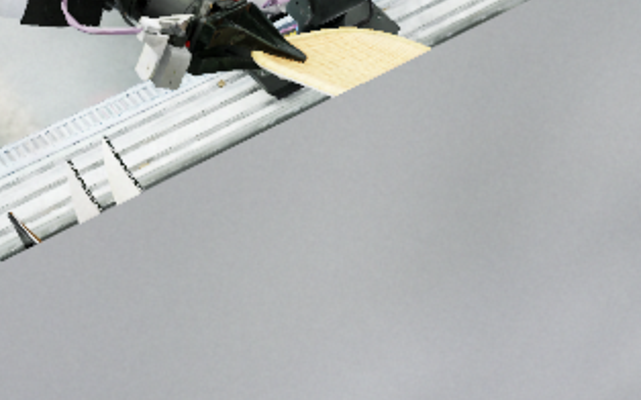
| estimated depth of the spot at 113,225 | 0.573 meters |
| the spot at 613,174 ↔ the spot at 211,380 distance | 0.250 meters |
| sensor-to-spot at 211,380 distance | 0.688 meters |
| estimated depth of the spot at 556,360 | 0.911 meters |
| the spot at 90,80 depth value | 1.908 meters |
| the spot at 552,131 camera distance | 0.725 meters |
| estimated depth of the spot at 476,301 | 0.795 meters |
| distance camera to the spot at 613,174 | 0.795 meters |
